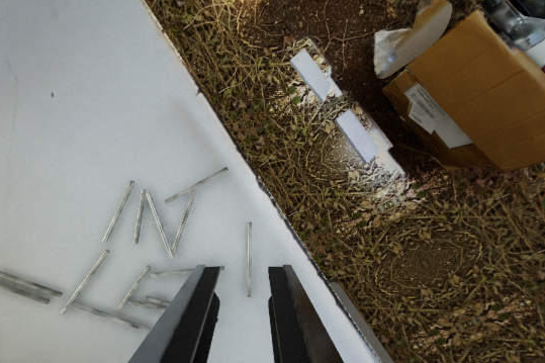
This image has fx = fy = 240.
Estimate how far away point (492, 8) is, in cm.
44.9
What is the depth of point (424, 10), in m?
0.83
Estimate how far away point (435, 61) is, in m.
0.55
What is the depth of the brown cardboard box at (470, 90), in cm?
50.6
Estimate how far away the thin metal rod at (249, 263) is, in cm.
14.7
